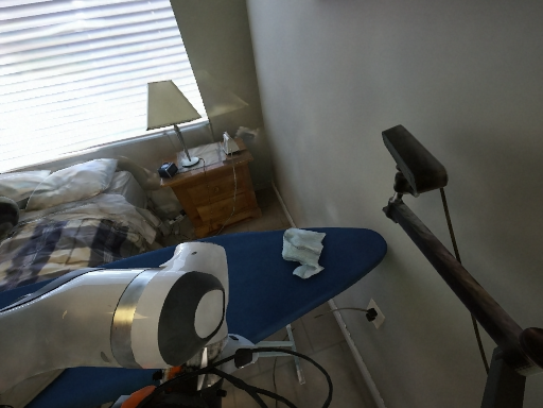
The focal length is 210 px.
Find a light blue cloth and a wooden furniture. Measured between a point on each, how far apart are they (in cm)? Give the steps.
Light blue cloth: at (311, 245), depth ≈ 55.5 cm
Wooden furniture: at (216, 186), depth ≈ 159.6 cm
Difference in the image plane ≈ 57.8 cm
Depth difference = 159.6 - 55.5 = 104.1 cm
Distance = √(difference in the image plane² + depth difference²) = √(57.8² + 104.1²) = 119.1 cm
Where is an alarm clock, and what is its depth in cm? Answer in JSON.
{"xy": [171, 168], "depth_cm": 142.7}
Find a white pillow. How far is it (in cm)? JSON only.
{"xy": [84, 177], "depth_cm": 127.4}
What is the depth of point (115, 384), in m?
0.443
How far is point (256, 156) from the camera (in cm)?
201.6
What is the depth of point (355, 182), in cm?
66.0
